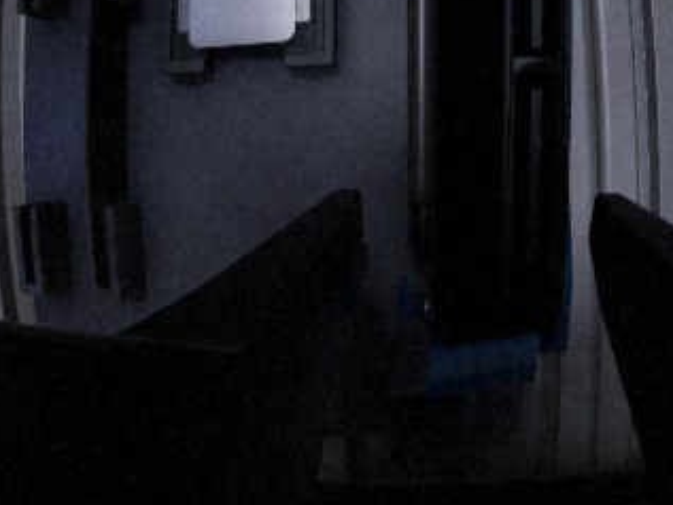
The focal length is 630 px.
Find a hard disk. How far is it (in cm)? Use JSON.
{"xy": [478, 141], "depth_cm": 8.6}
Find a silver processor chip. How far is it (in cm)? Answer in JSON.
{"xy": [268, 3], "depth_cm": 21.5}
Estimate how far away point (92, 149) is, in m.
0.20
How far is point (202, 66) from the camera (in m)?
0.22
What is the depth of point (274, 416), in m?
0.07
